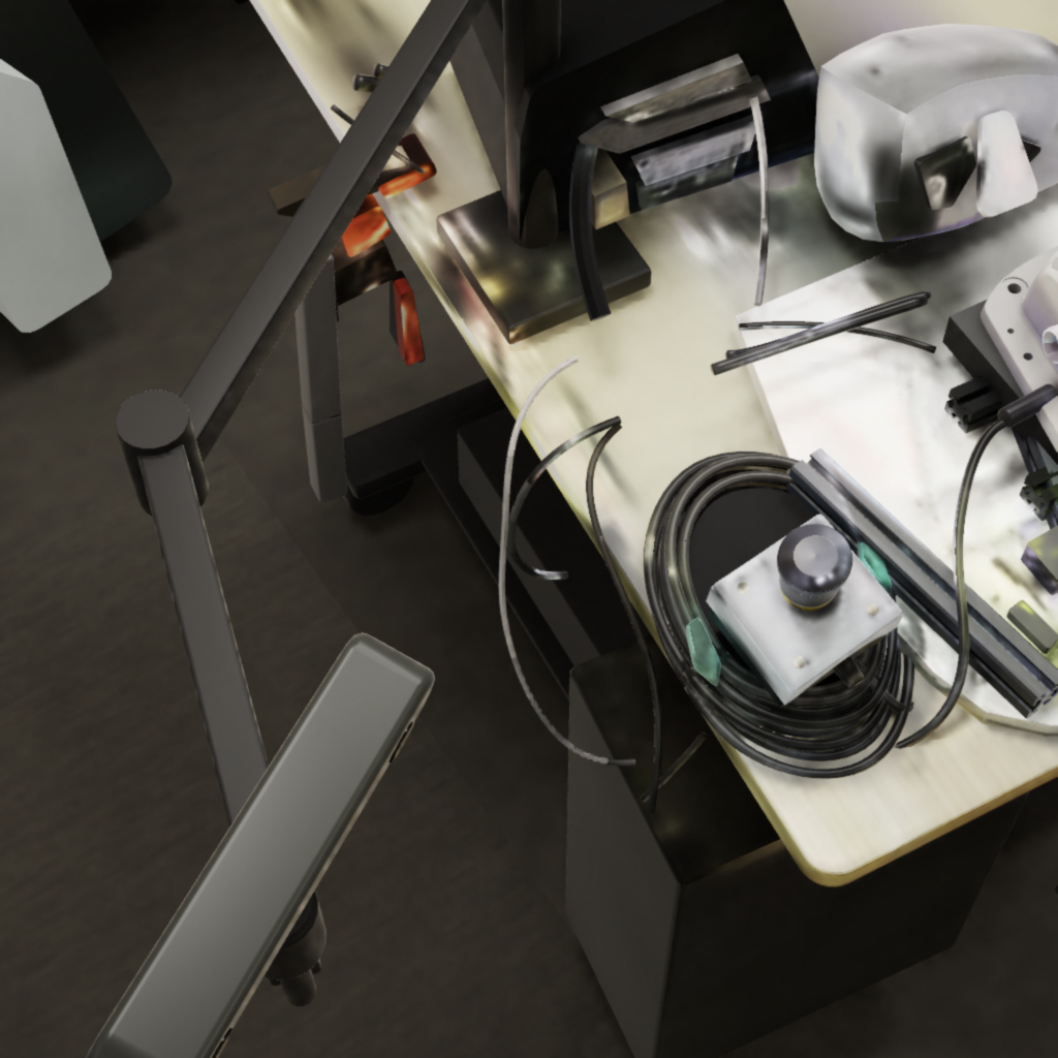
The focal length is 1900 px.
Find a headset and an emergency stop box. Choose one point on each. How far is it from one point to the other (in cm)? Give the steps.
Headset: pixel (959, 134), depth ≈ 123.0 cm
Emergency stop box: pixel (811, 623), depth ≈ 104.9 cm
Difference in the image plane ≈ 33.0 cm
Depth difference = 123.0 - 104.9 = 18.1 cm
Distance = √(difference in the image plane² + depth difference²) = √(33.0² + 18.1²) = 37.6 cm
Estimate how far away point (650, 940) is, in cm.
147.6
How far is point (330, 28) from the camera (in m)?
1.435
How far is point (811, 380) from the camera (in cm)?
123.6
